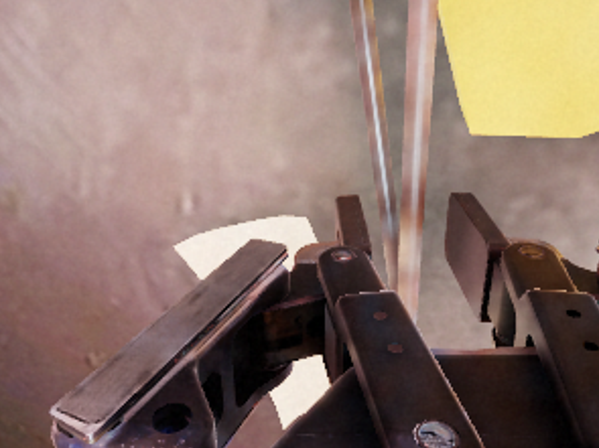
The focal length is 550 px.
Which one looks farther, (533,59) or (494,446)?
(533,59)

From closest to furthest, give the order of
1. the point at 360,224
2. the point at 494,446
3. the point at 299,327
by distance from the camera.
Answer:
the point at 494,446, the point at 299,327, the point at 360,224

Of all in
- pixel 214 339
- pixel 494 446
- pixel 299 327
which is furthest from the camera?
pixel 299 327

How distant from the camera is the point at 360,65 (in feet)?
0.47

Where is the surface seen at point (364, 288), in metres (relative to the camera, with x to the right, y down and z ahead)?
(0.013, 0.013, 0.111)

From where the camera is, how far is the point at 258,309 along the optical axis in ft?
0.37

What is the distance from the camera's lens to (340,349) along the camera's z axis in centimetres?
10.5

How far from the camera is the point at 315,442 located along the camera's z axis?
3.15 inches

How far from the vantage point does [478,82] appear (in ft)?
0.44

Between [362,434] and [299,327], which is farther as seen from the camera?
[299,327]

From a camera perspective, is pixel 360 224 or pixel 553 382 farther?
pixel 360 224

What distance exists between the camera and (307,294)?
0.396ft

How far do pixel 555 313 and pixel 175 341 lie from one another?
0.07 metres

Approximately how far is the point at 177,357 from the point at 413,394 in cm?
3.8

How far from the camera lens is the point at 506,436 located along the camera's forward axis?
8.0 centimetres

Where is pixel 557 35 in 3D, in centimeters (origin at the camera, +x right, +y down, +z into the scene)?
(5.9, -4.4, 12.7)

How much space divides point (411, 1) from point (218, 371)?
90mm

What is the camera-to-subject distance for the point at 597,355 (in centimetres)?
8.6

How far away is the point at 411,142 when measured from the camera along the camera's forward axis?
143 millimetres

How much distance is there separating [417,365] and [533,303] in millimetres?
30

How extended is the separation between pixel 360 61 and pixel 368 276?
0.06m

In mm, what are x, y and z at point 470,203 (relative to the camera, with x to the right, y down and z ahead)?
(48, -6, 156)

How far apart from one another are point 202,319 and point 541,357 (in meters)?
0.06
